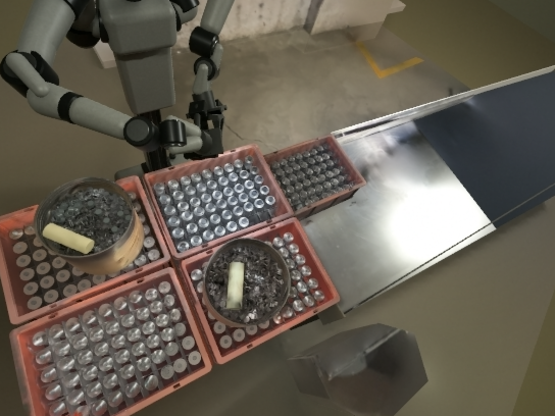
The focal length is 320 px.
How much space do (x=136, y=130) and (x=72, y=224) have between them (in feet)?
1.051

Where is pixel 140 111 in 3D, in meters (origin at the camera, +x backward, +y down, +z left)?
(-1.155, -0.358, 0.510)

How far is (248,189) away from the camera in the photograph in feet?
3.541

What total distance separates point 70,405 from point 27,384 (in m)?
0.115

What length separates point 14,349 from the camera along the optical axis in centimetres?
72.2

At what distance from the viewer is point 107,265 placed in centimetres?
79.7

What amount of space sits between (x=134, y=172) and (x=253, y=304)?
1.408 metres

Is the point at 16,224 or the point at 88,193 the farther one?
the point at 16,224

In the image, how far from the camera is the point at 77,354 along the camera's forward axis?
0.801 m

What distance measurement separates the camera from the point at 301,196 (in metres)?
1.317

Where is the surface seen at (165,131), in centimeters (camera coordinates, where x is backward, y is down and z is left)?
(-66.4, -16.4, 23.8)

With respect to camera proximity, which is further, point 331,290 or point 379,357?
point 379,357

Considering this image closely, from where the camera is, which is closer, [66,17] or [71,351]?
[66,17]

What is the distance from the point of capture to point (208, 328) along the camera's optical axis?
0.831 m

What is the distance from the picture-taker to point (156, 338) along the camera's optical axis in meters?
0.828

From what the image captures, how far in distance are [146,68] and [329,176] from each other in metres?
0.819

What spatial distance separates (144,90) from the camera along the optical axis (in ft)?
3.555
